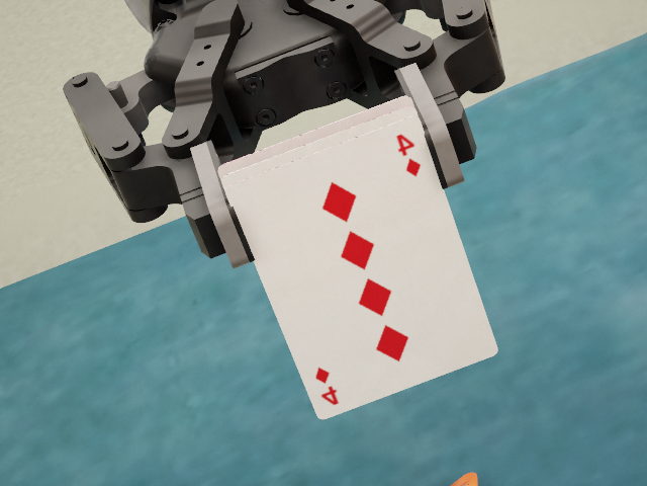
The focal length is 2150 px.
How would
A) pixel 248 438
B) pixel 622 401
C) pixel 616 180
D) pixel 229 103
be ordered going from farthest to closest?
pixel 616 180
pixel 248 438
pixel 622 401
pixel 229 103

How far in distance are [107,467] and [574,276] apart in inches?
8.54

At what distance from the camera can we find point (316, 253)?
60.5 cm

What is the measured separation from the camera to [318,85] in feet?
2.144

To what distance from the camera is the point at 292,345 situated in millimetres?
620

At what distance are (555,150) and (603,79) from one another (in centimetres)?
5.7

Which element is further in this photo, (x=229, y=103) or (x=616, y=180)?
(x=616, y=180)

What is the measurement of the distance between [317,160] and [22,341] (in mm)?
458

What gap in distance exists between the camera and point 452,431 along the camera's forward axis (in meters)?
0.872

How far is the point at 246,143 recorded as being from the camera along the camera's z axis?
657mm

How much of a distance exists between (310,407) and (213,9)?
286 mm

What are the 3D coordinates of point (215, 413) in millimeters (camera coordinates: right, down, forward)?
(-47, 74, 929)

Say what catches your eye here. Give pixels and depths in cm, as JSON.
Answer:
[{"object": "playing card", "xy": [343, 301], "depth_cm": 61.5}]

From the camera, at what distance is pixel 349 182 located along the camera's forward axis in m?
0.594

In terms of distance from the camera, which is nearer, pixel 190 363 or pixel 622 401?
pixel 622 401

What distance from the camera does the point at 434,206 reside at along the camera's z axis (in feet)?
1.980

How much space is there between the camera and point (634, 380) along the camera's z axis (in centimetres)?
86.2

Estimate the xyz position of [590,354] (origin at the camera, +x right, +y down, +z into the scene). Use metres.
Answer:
(0.110, 0.046, 0.883)
